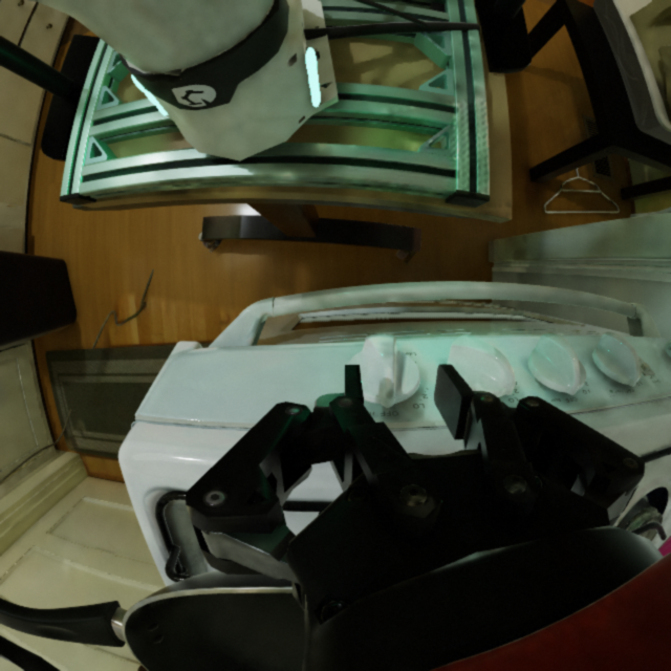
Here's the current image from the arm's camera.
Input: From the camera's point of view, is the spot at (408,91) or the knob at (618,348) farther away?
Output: The spot at (408,91).
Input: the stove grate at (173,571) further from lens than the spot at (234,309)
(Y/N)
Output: N.
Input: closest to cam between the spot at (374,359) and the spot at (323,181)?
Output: The spot at (374,359).
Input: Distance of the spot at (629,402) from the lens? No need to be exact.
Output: 0.20 m.
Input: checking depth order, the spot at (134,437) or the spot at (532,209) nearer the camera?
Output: The spot at (134,437).
